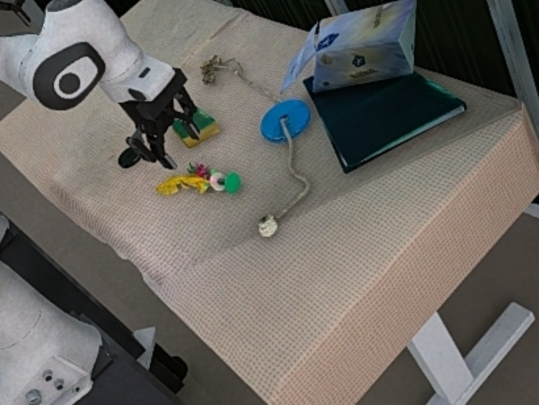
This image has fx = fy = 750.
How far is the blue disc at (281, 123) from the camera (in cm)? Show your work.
Actual span ≈ 10.4 cm
Edge pixels: (266, 139), (304, 102)
Span in the image = sqrt((304 - 266)^2 + (139 - 102)^2) = 53 px
Depth = focal length * actual span / span in the image = 750 * 10.4 / 53 = 147.2 cm
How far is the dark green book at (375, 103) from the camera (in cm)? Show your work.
Actual span ≈ 20.6 cm
Edge pixels: (324, 127), (428, 80)
Span in the image = sqrt((428 - 324)^2 + (127 - 80)^2) = 114 px
Depth = focal length * actual span / span in the image = 750 * 20.6 / 114 = 135.5 cm
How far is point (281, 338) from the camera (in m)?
1.131
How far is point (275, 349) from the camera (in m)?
1.123
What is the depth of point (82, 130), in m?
1.799
